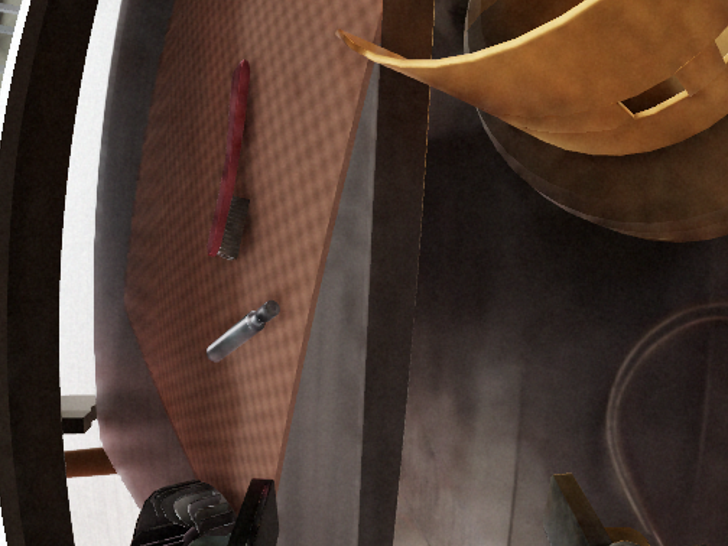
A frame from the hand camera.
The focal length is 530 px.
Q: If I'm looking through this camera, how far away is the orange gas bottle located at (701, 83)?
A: ~163 millimetres.
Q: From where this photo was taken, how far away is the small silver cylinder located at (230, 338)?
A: ~309 millimetres.
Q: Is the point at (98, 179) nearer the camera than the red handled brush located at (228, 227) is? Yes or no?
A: No.
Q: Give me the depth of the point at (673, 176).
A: ~220 millimetres.
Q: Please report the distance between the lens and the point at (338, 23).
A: ~255 millimetres.
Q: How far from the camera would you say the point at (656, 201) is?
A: ~235 millimetres.
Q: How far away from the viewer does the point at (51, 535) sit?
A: ~244 millimetres.
